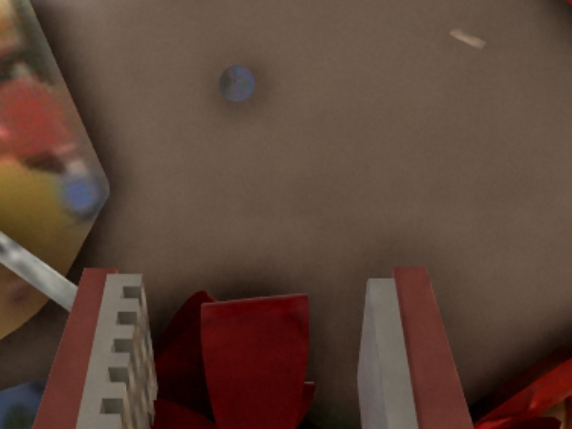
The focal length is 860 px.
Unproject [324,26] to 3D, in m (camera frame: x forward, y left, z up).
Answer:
(0.122, -0.005, 0.026)

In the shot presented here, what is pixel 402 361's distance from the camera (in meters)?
0.088

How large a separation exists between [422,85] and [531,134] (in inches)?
0.69

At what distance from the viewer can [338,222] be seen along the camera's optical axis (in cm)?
12.8

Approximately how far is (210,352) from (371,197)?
0.034 metres

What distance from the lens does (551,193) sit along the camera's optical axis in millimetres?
128

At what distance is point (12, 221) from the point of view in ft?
0.399

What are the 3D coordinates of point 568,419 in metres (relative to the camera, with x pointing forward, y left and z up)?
(0.134, -0.044, -0.032)

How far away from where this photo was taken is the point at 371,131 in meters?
0.125

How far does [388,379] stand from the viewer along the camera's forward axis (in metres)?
0.086

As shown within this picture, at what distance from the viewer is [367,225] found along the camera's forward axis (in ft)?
0.421

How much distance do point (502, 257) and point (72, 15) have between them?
72mm

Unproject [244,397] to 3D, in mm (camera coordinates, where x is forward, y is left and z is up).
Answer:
(114, 6, -25)

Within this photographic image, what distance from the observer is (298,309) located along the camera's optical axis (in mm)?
112

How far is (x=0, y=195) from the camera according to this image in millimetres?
121
